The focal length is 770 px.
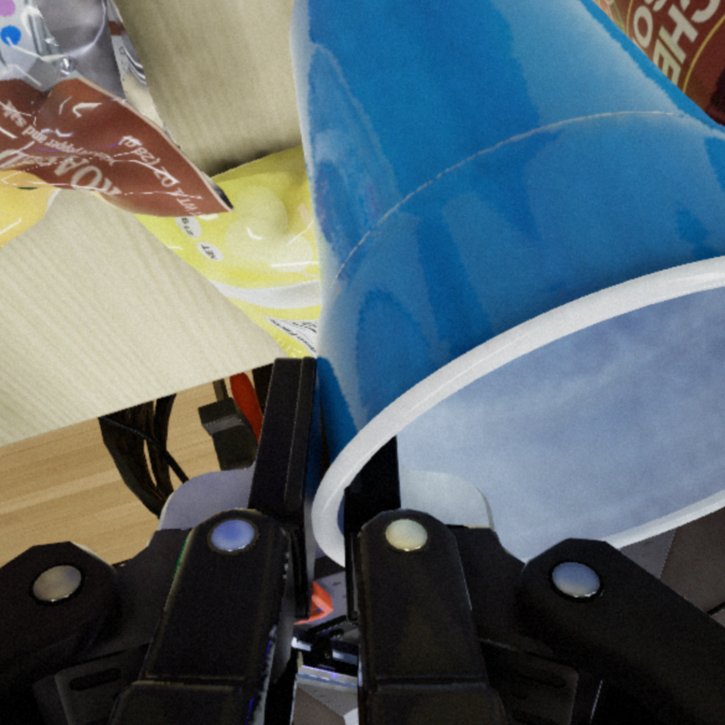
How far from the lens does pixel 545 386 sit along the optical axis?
165 millimetres

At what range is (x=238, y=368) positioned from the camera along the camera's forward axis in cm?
38.3

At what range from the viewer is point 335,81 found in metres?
0.134

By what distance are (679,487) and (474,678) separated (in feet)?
0.308

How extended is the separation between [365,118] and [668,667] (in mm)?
88

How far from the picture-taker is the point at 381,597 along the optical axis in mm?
80

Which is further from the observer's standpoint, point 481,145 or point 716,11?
point 716,11

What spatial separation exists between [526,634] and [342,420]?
0.037 m

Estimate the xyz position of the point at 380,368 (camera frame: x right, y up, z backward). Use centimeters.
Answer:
(0.2, -0.1, -9.7)

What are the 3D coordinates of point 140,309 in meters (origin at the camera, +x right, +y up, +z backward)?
(-0.097, 0.023, -0.335)

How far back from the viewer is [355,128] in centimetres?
12.3

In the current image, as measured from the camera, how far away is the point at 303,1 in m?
0.157

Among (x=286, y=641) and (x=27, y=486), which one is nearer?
(x=286, y=641)

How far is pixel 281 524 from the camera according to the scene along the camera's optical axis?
0.095 meters

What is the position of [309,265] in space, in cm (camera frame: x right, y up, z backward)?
(-2.0, 3.6, -28.3)

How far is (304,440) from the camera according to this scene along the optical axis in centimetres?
10.6

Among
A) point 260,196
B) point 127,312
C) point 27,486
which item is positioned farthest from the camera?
point 27,486

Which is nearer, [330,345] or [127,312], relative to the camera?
[330,345]

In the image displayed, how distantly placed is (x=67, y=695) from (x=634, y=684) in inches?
2.31

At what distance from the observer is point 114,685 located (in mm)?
84

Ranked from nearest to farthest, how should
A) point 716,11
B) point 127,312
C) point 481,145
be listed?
point 481,145, point 716,11, point 127,312

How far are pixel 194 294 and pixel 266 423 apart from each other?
23.6 centimetres

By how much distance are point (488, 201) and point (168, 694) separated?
2.54 inches
